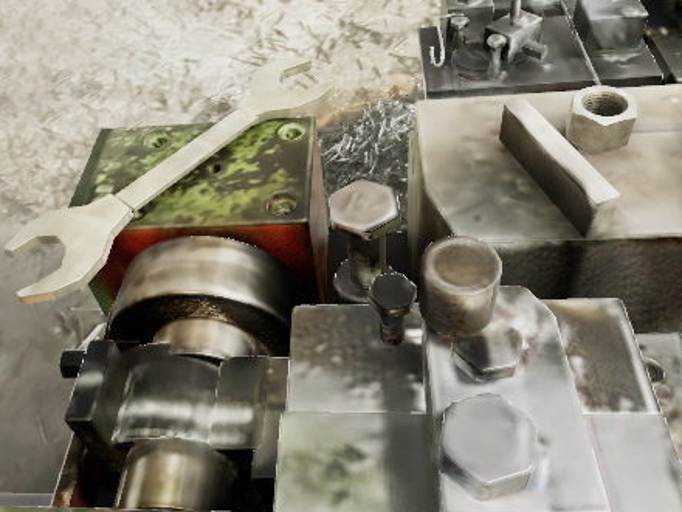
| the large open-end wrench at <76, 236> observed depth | 0.339 m |
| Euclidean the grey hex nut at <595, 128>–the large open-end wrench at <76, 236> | 0.263 m |
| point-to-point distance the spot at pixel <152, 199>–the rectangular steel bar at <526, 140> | 0.207 m |
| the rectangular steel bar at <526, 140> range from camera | 0.288 m |
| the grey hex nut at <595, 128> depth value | 0.293 m |
